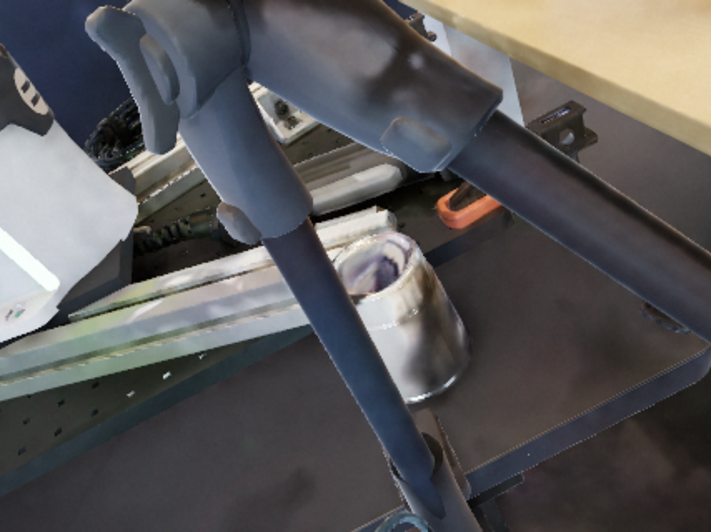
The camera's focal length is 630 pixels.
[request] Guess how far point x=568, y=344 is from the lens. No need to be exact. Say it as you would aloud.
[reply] thirteen inches
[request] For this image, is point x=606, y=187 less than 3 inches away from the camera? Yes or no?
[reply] no
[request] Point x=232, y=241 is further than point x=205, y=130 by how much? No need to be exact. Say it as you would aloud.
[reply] thirteen inches
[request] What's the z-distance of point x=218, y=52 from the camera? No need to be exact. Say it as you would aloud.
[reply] five inches
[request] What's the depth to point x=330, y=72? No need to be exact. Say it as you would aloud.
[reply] five inches
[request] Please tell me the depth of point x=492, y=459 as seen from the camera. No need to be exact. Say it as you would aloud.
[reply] eleven inches
